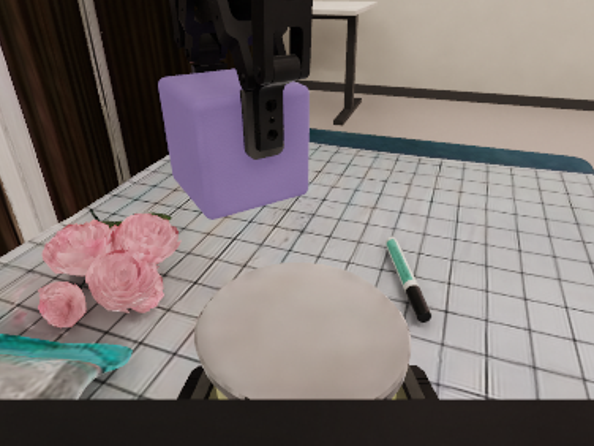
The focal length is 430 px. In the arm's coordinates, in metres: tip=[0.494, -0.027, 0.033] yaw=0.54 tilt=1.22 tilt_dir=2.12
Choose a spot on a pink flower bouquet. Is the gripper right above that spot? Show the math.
Pink flower bouquet: at (109, 269)
Spot straight below the gripper: (307, 408)
Offset right in the picture ≈ -0.179 m
Offset up in the picture ≈ 0.181 m
Picture right, in the arm's axes = (cos(yaw), sin(yaw)) = (cos(0.54), sin(0.54)) = (0.858, 0.514)
Picture up, in the arm's axes = (-sin(yaw), cos(yaw)) = (-0.514, 0.858)
Move = offset right * picture right + offset up * picture up = -0.179 * (0.858, 0.514) + 0.181 * (-0.514, 0.858) = (-0.247, 0.063) m
Goal = tip + move = (0.494, -0.027) + (-0.247, 0.063) = (0.247, 0.036) m
Length of the move = sqrt((-0.247)^2 + 0.063^2) = 0.255 m
Lined up (within 0.02 m)? 0.255 >= 0.02, so no
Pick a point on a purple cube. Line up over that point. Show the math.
Purple cube: at (196, 108)
Spot straight below the gripper: (307, 408)
Offset right in the picture ≈ -0.055 m
Offset up in the picture ≈ 0.080 m
Picture right, in the arm's axes = (cos(yaw), sin(yaw)) = (cos(0.54), sin(0.54)) = (0.858, 0.514)
Picture up, in the arm's axes = (-sin(yaw), cos(yaw)) = (-0.514, 0.858)
Move = offset right * picture right + offset up * picture up = -0.055 * (0.858, 0.514) + 0.080 * (-0.514, 0.858) = (-0.088, 0.040) m
Goal = tip + move = (0.494, -0.027) + (-0.088, 0.040) = (0.406, 0.013) m
Length of the move = sqrt((-0.088)^2 + 0.040^2) = 0.097 m
Lined up before moving (within 0.02 m)? 0.097 >= 0.02, so no
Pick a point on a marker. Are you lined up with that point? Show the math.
Marker: at (406, 272)
Spot straight below the gripper: (307, 408)
Offset right in the picture ≈ 0.109 m
Offset up in the picture ≈ 0.242 m
Picture right, in the arm's axes = (cos(yaw), sin(yaw)) = (cos(0.54), sin(0.54)) = (0.858, 0.514)
Picture up, in the arm's axes = (-sin(yaw), cos(yaw)) = (-0.514, 0.858)
Move = offset right * picture right + offset up * picture up = 0.109 * (0.858, 0.514) + 0.242 * (-0.514, 0.858) = (-0.031, 0.264) m
Goal = tip + move = (0.494, -0.027) + (-0.031, 0.264) = (0.463, 0.237) m
Length of the move = sqrt((-0.031)^2 + 0.264^2) = 0.266 m
Lined up (within 0.02 m)? 0.266 >= 0.02, so no
